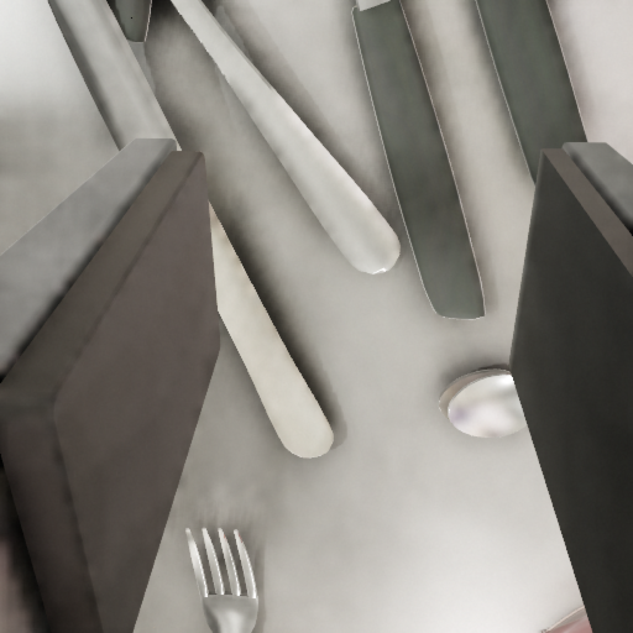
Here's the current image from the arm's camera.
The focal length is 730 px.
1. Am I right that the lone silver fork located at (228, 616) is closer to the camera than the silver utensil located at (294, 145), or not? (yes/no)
No.
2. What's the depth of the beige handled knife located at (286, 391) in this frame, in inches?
It's 10 inches away.
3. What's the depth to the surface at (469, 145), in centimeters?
Close to 21 centimeters.
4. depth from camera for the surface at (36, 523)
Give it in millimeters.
Approximately 39 millimeters.
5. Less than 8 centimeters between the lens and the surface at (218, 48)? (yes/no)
No.
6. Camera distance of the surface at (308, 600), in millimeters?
Somewhere near 298 millimeters.
